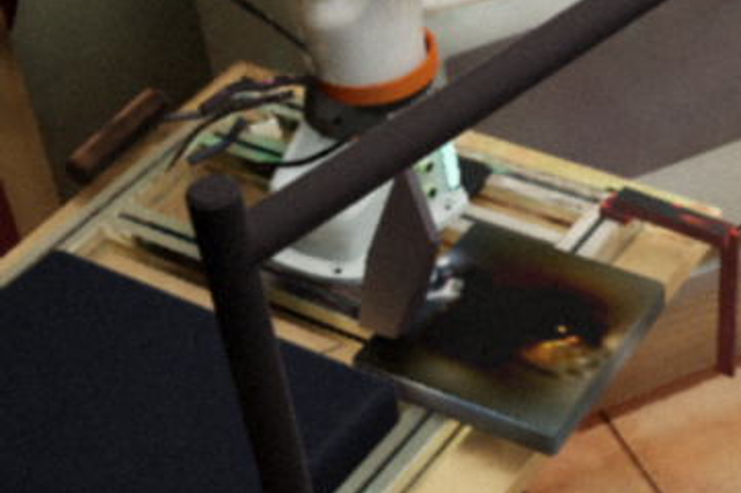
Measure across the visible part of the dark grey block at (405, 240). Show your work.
True size ≈ 13.2 cm
Endpoints: (381, 334), (420, 184)
Size in pixels = √((420 − 381)² + (334 − 184)²) = 155 px
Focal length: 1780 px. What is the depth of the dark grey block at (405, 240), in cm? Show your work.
Distance from the camera = focal length × true size ÷ size in pixels = 1780 × 13.2 ÷ 155 = 151.6 cm
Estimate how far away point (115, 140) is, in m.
1.82
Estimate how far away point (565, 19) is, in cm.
115.6
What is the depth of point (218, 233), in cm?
100.3
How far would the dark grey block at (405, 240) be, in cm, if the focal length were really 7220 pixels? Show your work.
Distance from the camera = focal length × true size ÷ size in pixels = 7220 × 13.2 ÷ 155 = 614.9 cm
